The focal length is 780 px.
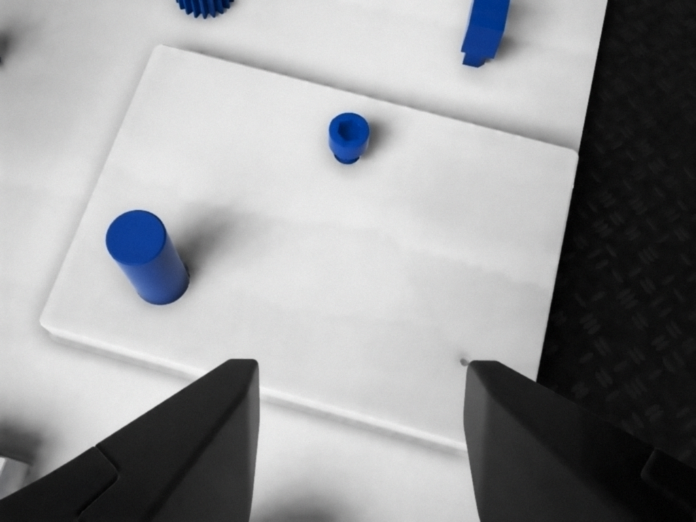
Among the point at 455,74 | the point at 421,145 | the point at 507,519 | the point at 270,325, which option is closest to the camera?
the point at 507,519

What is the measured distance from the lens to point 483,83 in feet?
0.937

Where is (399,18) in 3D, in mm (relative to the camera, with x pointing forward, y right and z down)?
(294, 19, -91)

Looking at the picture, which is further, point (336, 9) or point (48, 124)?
point (336, 9)

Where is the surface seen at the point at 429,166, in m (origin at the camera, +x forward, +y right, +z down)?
(0.258, 0.027, -0.031)

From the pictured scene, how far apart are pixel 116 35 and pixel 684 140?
213 millimetres

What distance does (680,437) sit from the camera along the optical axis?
25.2 cm

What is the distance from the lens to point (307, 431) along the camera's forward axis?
241mm

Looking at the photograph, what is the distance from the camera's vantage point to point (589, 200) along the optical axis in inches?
10.99

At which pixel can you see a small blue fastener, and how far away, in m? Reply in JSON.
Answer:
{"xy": [345, 147], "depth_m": 0.243}

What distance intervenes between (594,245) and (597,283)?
0.014 meters

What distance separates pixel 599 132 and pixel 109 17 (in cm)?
18.6

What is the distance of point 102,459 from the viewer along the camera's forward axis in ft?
0.238

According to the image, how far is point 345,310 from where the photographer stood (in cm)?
24.0

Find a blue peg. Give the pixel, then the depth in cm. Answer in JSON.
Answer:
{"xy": [153, 257], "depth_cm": 20.6}

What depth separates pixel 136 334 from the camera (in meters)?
0.235

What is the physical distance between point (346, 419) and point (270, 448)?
0.082 feet

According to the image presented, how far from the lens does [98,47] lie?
284 mm

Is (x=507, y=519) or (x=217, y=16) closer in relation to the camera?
(x=507, y=519)
